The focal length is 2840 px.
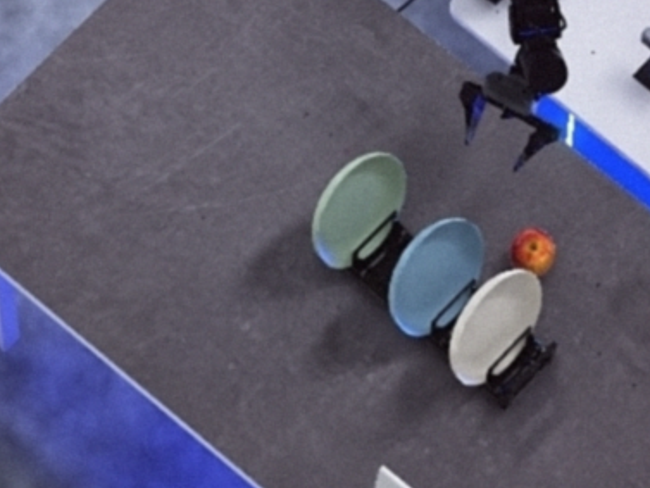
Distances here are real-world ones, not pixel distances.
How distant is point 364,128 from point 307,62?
14.7 centimetres

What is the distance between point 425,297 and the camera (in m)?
4.411

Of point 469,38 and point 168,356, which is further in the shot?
point 469,38

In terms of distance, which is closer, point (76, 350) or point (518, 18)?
point (518, 18)

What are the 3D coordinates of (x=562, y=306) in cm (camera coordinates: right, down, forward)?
(37.6, 9.8, 447.9)

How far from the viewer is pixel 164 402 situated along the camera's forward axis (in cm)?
438.0

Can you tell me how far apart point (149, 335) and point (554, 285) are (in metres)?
0.645

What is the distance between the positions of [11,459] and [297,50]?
39.71 inches

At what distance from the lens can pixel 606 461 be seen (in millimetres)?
4385

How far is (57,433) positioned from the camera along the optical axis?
5148 mm

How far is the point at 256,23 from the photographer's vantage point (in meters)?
4.638

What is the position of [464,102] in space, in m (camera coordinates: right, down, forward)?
(0.217, -0.220, 4.405)

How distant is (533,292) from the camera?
439.2cm

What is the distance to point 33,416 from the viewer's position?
16.921 ft

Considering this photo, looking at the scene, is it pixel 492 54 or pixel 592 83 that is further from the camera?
pixel 492 54

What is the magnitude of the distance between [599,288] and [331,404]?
470mm

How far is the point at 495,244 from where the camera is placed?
451.3cm
